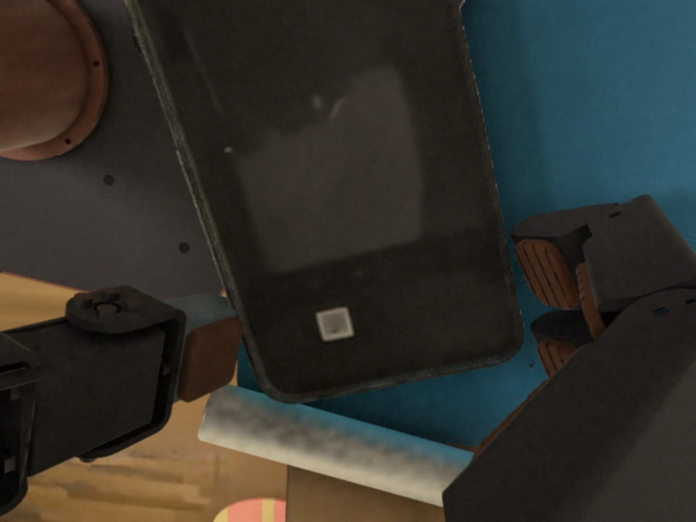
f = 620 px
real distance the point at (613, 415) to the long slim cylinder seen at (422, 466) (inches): 5
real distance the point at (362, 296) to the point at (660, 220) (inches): 3
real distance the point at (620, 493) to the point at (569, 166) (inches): 5
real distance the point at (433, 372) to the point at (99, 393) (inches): 3
